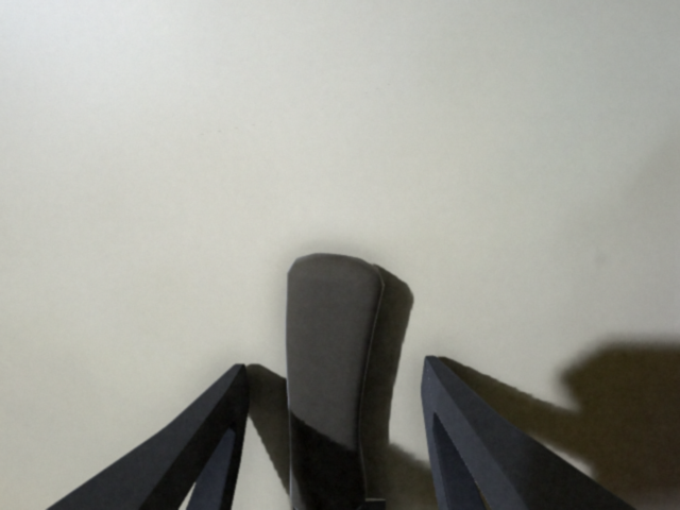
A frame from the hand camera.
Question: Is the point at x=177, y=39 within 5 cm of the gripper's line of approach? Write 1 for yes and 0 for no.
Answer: 0

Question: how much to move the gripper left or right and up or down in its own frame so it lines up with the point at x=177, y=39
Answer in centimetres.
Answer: 3.8 left / 8.4 up

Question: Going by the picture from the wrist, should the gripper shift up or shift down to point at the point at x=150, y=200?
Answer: up

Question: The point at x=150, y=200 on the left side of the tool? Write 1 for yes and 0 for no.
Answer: 1

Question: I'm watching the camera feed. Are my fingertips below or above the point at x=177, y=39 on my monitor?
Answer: below

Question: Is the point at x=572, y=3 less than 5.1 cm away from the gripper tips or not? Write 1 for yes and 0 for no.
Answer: 0

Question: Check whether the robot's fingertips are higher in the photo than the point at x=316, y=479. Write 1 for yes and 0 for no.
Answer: 1

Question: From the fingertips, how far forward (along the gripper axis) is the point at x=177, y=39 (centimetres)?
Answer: 2.5

